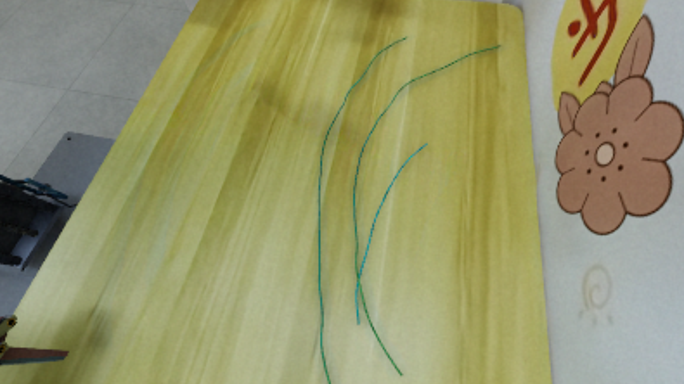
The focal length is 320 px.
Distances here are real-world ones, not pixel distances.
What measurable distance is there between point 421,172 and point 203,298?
31.1 cm

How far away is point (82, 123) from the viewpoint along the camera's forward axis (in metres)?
1.456

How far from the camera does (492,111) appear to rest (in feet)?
1.513

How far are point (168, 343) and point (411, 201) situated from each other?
0.321 metres

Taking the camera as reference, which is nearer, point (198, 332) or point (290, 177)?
point (198, 332)

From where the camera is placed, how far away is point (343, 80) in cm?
50.5

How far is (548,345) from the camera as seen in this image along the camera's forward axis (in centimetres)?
34.3

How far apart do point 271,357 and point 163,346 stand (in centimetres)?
11.9

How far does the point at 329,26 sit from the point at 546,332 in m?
0.553

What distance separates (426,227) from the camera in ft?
1.323

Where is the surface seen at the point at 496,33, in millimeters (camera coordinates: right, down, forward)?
(274, -279, 521)

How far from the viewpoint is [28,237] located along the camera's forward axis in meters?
0.762

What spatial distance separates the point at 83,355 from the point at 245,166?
0.874 ft

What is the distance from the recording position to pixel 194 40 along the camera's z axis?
1.846ft

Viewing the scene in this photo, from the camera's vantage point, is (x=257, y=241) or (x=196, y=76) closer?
(x=257, y=241)

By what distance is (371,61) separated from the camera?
0.509 meters

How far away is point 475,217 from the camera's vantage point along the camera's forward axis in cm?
40.3

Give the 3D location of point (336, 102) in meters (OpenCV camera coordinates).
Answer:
(-0.002, -0.141, 0.489)

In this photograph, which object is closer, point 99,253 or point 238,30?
point 99,253

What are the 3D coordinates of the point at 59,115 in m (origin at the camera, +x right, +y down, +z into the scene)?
(-1.213, -0.351, 1.484)

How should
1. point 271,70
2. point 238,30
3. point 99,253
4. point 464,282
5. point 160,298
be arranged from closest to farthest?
1. point 464,282
2. point 160,298
3. point 99,253
4. point 271,70
5. point 238,30

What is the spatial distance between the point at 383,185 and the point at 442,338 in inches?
7.55

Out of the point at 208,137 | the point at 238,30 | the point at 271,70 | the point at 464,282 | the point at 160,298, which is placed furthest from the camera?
the point at 238,30
